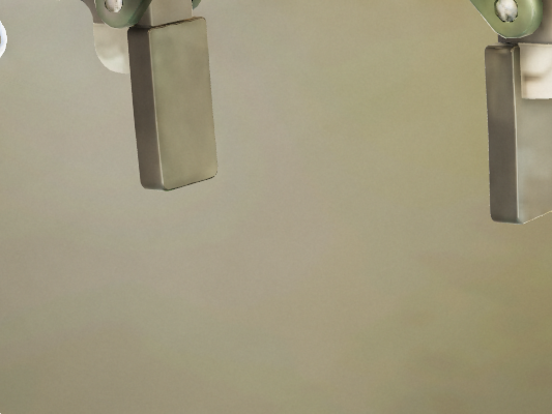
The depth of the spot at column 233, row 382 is forty-four inches.
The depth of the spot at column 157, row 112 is nineteen inches.
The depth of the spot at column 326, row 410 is forty-three inches.
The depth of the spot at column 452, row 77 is fifty-four inches.
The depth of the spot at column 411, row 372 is forty-four inches.
